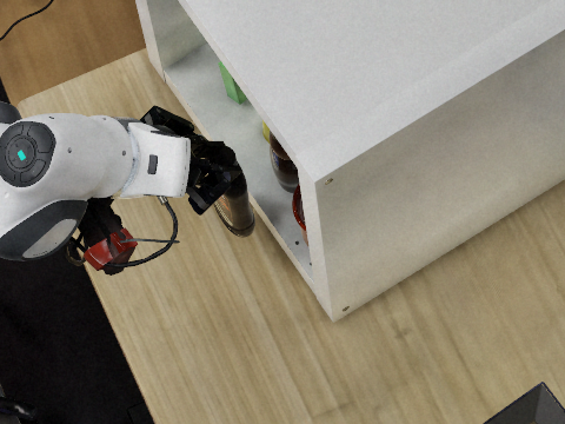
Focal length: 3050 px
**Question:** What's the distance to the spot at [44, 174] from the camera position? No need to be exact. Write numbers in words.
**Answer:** three hundred eleven centimetres

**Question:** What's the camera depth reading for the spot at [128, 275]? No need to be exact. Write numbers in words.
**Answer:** three hundred fifty-eight centimetres

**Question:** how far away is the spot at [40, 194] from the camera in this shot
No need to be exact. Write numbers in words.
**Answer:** three hundred thirteen centimetres

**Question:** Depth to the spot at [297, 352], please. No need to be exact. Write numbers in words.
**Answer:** three hundred fifty-three centimetres

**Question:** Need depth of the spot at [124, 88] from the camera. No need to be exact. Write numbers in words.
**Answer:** three hundred sixty-eight centimetres

